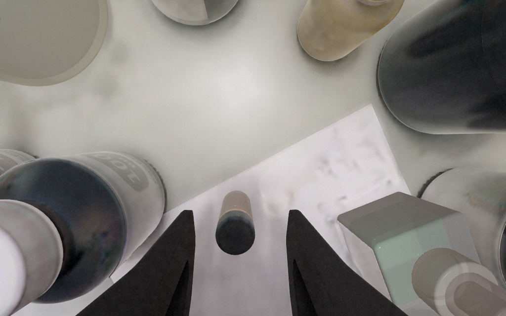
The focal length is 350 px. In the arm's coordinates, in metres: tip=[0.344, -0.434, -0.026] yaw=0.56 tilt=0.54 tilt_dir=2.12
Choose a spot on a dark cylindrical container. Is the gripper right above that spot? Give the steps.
Dark cylindrical container: pixel (413, 62)
Where the gripper would land: (240, 189)
Offset right in the picture ≈ 0.070 m
Offset up in the picture ≈ 0.057 m
Picture right, in the arm's axes = (cos(yaw), sin(yaw)) = (cos(0.56), sin(0.56)) = (0.847, 0.531)
Picture up, in the arm's axes = (-sin(yaw), cos(yaw)) = (-0.531, 0.847)
Move = offset right × picture right + offset up × picture up = 0.070 × (0.847, 0.531) + 0.057 × (-0.531, 0.847) = (0.029, 0.085) m
Goal = tip + move = (0.344, -0.434) + (0.029, 0.085) = (0.373, -0.349) m
Distance to move = √(0.029² + 0.085²) = 0.090 m
Lined up (within 0.02 m)? 0.090 ≥ 0.02, so no
